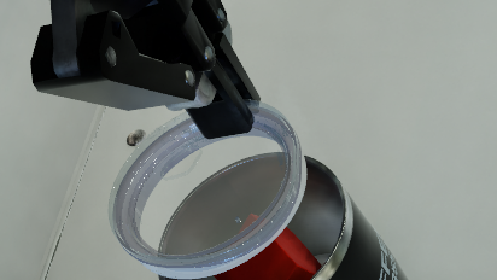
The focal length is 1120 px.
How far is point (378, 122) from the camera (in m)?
0.602
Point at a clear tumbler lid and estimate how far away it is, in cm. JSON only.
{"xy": [264, 196], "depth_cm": 41.0}
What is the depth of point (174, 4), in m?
0.375
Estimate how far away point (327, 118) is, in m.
0.619
